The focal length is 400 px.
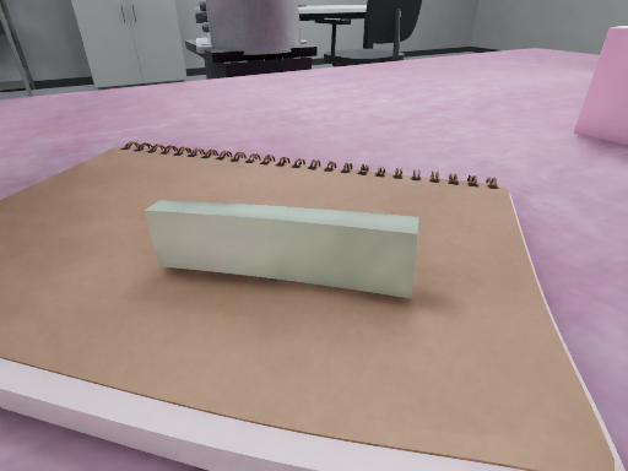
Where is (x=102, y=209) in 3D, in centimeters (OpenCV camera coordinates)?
(-8.6, -1.1, 16.1)

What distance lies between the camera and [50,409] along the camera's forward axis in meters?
0.09

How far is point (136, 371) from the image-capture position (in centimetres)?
9.1

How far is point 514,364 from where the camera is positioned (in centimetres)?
8.6

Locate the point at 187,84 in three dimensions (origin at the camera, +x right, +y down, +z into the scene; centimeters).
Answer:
(-14.0, -16.7, 43.6)

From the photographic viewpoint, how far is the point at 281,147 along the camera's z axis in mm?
255

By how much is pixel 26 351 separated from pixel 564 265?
16.9 cm

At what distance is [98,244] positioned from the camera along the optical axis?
13.8 cm

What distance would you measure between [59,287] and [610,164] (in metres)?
0.28

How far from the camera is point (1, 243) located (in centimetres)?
13.9

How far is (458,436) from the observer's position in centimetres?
7.1

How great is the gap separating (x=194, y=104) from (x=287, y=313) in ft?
0.99

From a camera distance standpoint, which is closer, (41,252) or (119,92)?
(41,252)

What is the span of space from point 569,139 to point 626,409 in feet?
0.74

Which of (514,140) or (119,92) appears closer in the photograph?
(514,140)

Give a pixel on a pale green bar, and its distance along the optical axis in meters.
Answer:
(173, 227), 0.114 meters

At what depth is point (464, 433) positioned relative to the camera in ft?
0.23

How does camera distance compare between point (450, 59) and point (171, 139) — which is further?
point (450, 59)
